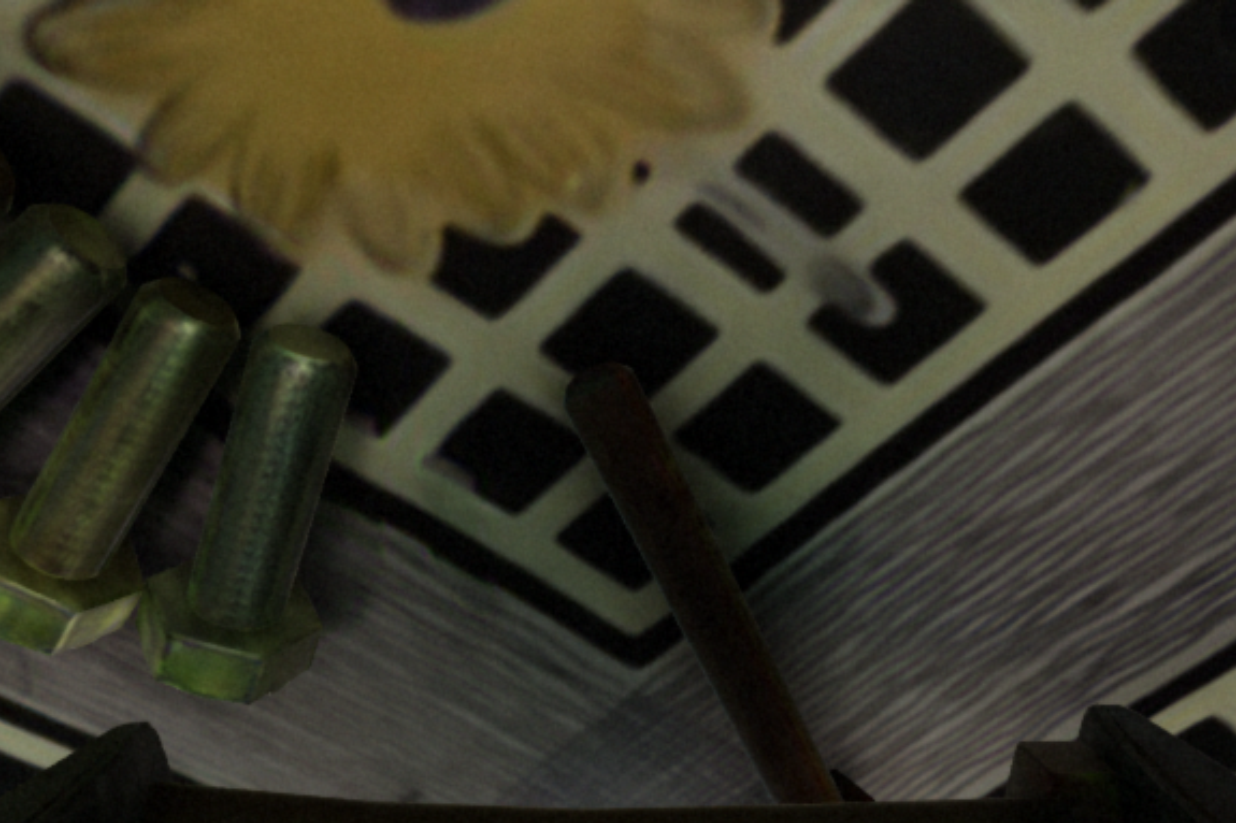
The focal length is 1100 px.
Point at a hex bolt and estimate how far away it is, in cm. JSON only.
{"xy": [248, 561], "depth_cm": 12.7}
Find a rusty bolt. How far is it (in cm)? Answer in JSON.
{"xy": [673, 508], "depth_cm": 13.1}
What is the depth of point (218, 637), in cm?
12.9
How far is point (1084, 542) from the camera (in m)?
0.146
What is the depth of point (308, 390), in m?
0.119
